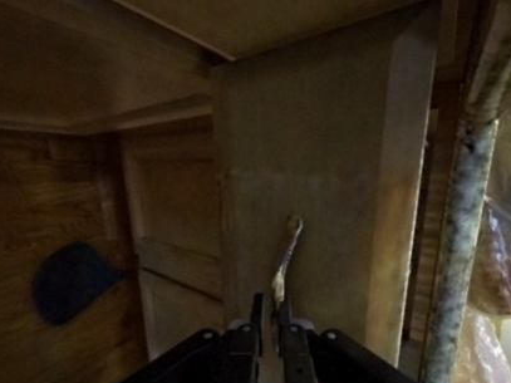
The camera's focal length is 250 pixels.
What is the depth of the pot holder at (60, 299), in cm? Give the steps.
True size ~ 18.6 cm
Edge pixels: (53, 255), (91, 303)
Apparent size = sqrt((91 - 53)**2 + (303 - 255)**2) = 61 px
Depth = focal length * true size / apparent size = 250 * 18.6 / 61 = 76.2 cm
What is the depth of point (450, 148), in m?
0.29
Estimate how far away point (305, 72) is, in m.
0.14
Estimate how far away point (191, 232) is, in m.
0.58
